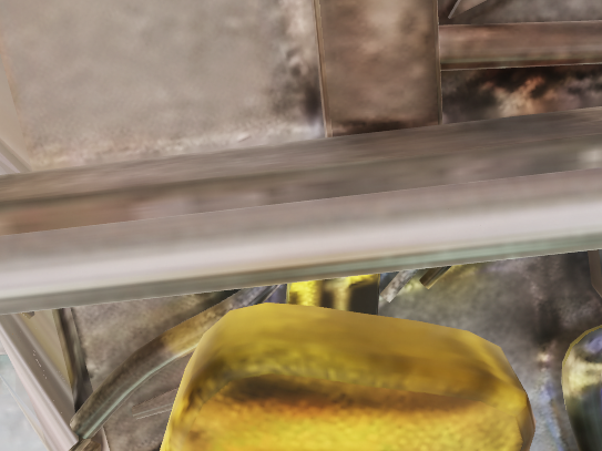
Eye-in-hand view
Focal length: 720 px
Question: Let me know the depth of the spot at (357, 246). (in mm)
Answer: Maybe 172mm.

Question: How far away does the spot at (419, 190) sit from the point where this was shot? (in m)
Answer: 0.178m, roughly.

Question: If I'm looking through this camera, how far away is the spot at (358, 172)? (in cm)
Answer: About 20.4cm.

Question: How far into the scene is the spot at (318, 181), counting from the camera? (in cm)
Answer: Somewhere near 20.5cm.

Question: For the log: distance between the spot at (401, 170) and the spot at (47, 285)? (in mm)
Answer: Just about 100mm.

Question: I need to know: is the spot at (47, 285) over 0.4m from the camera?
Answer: no

